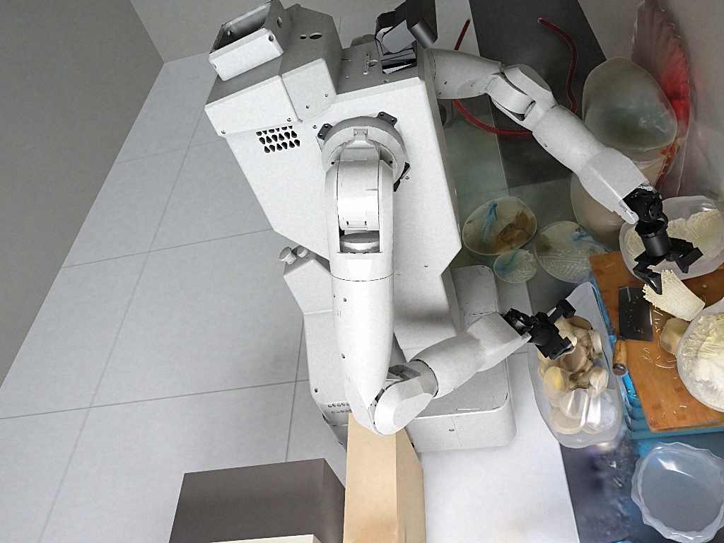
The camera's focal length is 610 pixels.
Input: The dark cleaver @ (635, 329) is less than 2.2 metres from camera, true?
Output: Yes.
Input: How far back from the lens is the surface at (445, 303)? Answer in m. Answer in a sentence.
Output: The image puts the surface at (445, 303) at a depth of 1.46 metres.
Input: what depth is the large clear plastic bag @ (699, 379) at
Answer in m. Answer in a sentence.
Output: The depth at the large clear plastic bag @ (699, 379) is 1.28 metres.
